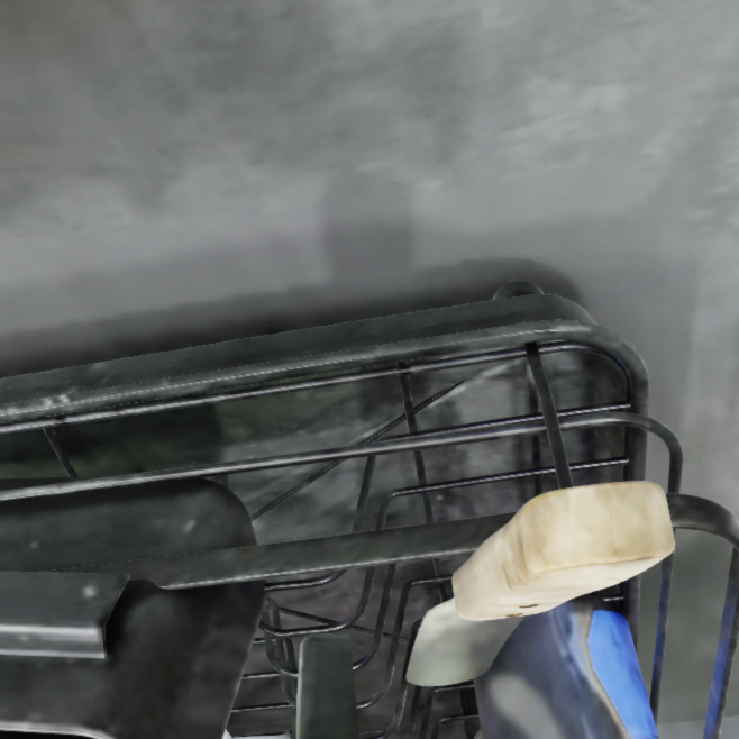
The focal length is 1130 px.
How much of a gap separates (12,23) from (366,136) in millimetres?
102

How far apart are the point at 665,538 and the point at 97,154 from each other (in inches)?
8.33

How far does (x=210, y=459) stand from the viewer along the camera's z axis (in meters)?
0.413

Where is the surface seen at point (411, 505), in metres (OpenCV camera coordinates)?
(0.016, 0.053, 0.437)

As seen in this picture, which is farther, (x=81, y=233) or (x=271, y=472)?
(x=271, y=472)

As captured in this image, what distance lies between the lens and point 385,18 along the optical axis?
0.312 metres

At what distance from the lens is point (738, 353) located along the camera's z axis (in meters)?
0.405

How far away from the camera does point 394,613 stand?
49.0 centimetres

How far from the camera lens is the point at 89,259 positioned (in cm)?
36.5

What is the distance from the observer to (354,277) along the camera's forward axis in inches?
14.75

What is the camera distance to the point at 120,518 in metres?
0.302

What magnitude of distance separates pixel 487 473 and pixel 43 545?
179 millimetres

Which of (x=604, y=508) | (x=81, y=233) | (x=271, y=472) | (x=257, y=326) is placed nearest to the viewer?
(x=604, y=508)

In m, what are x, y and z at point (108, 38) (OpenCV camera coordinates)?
(-0.071, -0.089, 0.313)

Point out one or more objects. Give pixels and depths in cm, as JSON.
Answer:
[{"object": "wooden-handled utensil", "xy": [592, 552], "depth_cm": 19.7}]

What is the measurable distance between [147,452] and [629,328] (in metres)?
0.174

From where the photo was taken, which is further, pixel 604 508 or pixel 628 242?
pixel 628 242

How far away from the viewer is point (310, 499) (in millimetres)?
432
